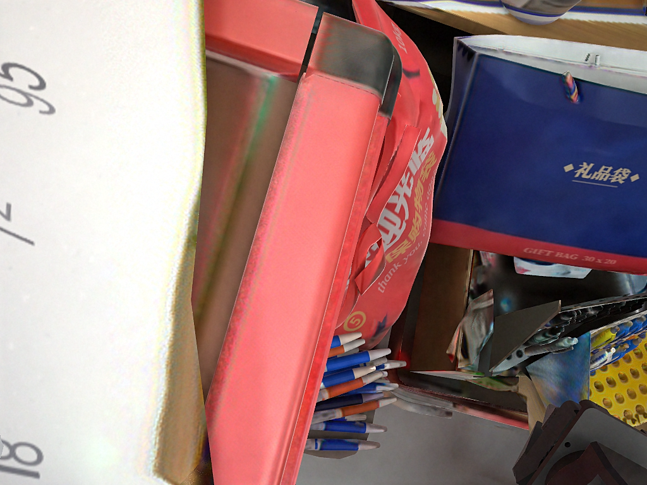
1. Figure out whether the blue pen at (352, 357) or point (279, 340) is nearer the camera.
Point (279, 340)
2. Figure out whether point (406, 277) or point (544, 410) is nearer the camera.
Point (406, 277)
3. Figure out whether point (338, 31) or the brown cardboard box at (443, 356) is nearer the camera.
Point (338, 31)
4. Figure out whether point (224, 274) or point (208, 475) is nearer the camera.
Point (208, 475)
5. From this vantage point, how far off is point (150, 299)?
About 30.0 centimetres
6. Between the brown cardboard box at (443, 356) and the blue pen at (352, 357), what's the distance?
About 22.6 centimetres
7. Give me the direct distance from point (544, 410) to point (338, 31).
About 54.0 centimetres
